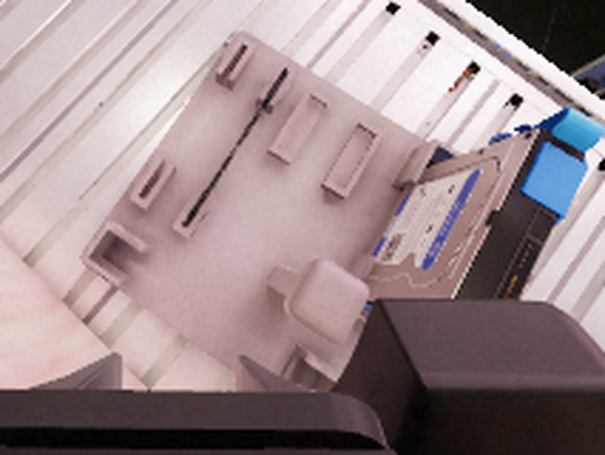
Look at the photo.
Q1. Camera distance of the point at 203,231? Answer in centimeters. Answer in JSON.
A1. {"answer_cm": 36.4}

Q2. The point at 265,427 or the point at 240,180, farther from camera? Answer in JSON.
A2. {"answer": "point at 240,180"}

Q3. The point at 336,203 is how far from the camera? Answer in centimeters. Answer in JSON.
A3. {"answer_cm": 38.3}

